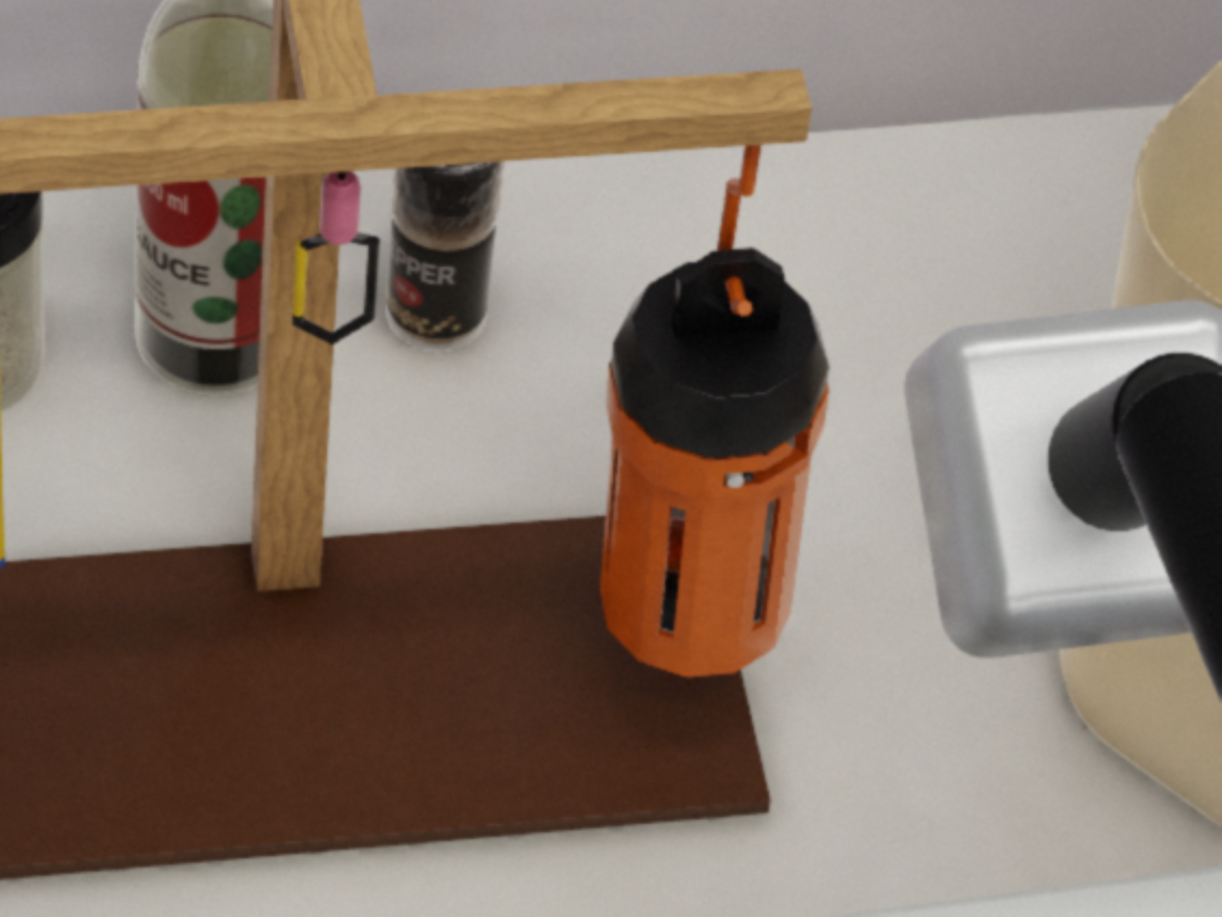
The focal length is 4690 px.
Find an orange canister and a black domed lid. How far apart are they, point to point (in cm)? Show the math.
Orange canister: pixel (744, 579), depth ≈ 165.5 cm
Black domed lid: pixel (692, 384), depth ≈ 158.2 cm
Difference in the image plane ≈ 7.2 cm
Depth difference = 165.5 - 158.2 = 7.3 cm
Straight-line distance = √(difference in the image plane² + depth difference²) = √(7.2² + 7.3²) = 10.3 cm
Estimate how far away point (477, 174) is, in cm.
179.7
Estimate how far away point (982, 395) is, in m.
0.60
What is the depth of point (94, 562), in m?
1.78
